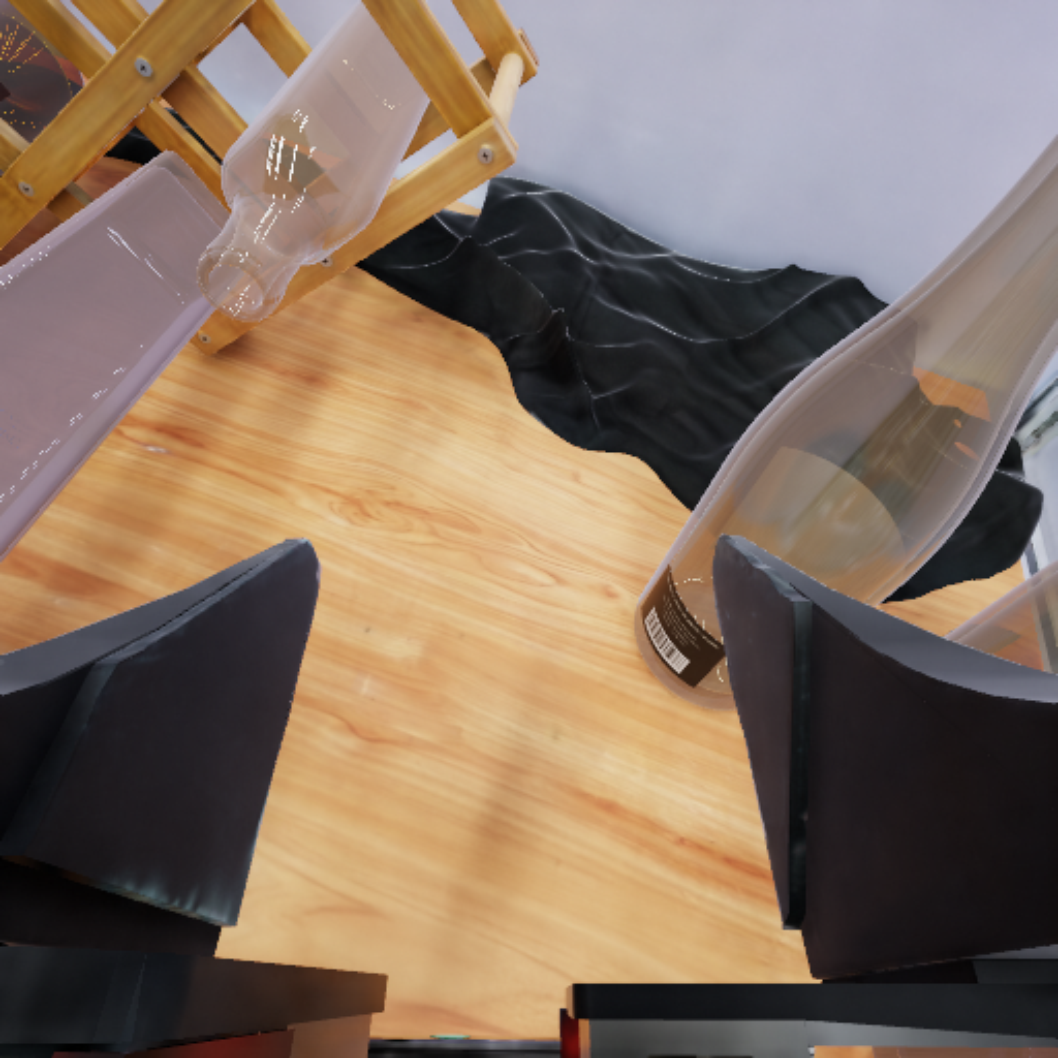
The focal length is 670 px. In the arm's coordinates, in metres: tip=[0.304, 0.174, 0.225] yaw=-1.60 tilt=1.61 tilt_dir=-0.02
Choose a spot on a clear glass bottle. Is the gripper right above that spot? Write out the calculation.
Clear glass bottle: at (319, 180)
Spot straight below the gripper: (432, 789)
Gap right in the image: about -0.078 m
Gap up in the image: about 0.192 m
Image right, in the arm's axes = (cos(yaw), sin(yaw)) = (cos(-1.60), sin(-1.60)) = (-0.029, -1.000)
Image up, in the arm's axes = (-sin(yaw), cos(yaw)) = (1.000, -0.029)
Move = gap right * image right + gap up * image up = -0.078 * (-0.029, -1.000) + 0.192 * (1.000, -0.029) = (0.194, 0.072) m
New position = tip + move = (0.304, 0.174) + (0.194, 0.072) = (0.498, 0.246) m
Distance to move = sqrt(0.194^2 + 0.072^2) = 0.207 m
Lined up (within 0.02 m)? 0.207 >= 0.02, so no
